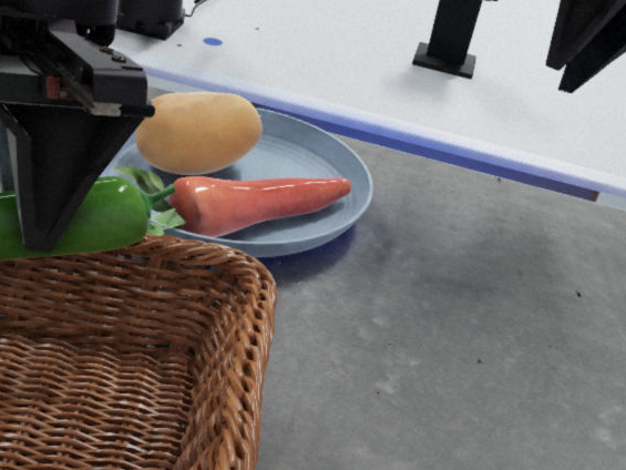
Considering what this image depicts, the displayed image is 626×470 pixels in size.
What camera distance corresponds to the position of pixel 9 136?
306 mm

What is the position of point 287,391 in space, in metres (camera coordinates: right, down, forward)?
(-0.013, 0.084, 0.419)

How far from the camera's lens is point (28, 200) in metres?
0.318

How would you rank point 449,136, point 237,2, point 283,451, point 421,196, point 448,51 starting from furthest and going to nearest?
point 237,2
point 448,51
point 449,136
point 421,196
point 283,451

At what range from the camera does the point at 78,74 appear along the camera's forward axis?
262mm

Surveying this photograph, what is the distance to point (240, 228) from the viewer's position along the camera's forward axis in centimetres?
52.2

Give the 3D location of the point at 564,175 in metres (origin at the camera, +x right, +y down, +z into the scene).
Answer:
(0.228, -0.053, 0.703)

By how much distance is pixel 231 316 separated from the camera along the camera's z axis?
1.254 ft

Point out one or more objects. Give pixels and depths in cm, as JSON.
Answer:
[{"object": "potato", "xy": [181, 119], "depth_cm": 54.4}, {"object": "carrot", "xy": [191, 210], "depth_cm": 49.1}]

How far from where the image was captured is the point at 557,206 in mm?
645

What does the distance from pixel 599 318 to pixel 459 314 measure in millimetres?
103

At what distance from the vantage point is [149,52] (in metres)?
0.758

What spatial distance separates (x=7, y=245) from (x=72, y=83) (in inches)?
3.87

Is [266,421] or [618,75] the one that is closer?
[266,421]

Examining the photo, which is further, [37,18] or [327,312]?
[327,312]

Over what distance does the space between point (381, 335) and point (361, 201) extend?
0.125 m

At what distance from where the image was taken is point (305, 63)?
0.798 m

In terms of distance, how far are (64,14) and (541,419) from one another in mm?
316
